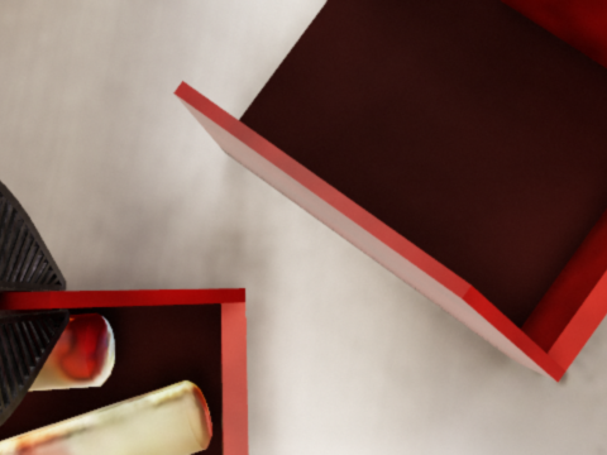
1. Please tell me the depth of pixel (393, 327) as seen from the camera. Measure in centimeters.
24.1 centimeters
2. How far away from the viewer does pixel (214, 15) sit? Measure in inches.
10.1 inches
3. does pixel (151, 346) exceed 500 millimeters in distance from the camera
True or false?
false
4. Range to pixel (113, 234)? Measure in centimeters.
25.1 centimeters
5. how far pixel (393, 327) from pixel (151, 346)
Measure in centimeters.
8.2 centimeters
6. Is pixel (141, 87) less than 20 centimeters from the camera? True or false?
false
